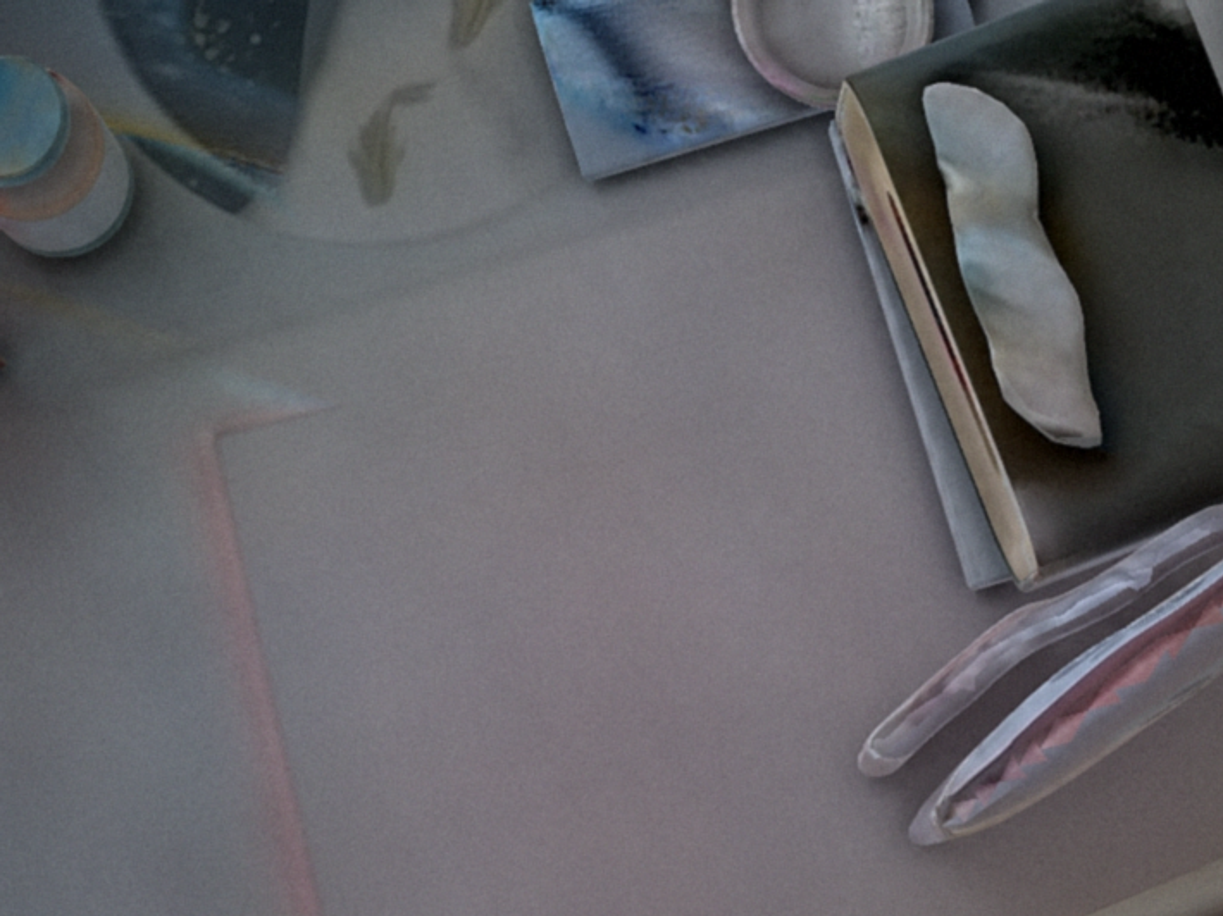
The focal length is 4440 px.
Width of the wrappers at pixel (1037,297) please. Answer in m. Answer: around 0.03 metres
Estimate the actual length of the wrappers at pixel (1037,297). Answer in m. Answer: around 0.13 metres
